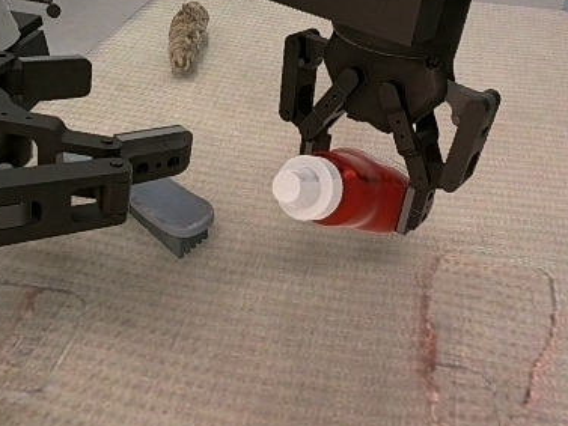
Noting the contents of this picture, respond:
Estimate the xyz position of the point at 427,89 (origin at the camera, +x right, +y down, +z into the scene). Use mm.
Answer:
(81, -70, 336)

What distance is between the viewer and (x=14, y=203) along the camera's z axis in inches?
8.09

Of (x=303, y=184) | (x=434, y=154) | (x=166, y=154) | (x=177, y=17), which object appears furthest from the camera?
(x=177, y=17)

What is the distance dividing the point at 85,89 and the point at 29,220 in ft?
0.450

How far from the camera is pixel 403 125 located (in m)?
0.348

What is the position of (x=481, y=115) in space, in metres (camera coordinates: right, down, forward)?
(0.107, -0.053, 0.322)

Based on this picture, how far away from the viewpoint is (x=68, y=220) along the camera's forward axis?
221 millimetres

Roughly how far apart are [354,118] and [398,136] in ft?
0.116

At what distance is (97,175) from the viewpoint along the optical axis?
219 mm

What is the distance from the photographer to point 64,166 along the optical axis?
0.219 metres

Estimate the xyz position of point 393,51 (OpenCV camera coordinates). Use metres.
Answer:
(0.059, -0.086, 0.316)

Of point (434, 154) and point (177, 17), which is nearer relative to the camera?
point (434, 154)

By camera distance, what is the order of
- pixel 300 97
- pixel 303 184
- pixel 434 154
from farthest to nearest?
pixel 300 97
pixel 434 154
pixel 303 184

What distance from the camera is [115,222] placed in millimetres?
235

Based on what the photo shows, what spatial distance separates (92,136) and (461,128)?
0.199m

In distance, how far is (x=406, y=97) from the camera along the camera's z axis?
0.346 m

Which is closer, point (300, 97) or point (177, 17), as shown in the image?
point (300, 97)

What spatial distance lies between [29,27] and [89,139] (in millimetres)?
632

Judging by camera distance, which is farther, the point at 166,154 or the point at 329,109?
the point at 329,109

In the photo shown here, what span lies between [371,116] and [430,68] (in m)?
0.049

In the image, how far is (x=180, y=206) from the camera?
1.535ft

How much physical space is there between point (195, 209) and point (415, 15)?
25.8 centimetres

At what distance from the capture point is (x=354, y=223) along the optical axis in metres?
0.362
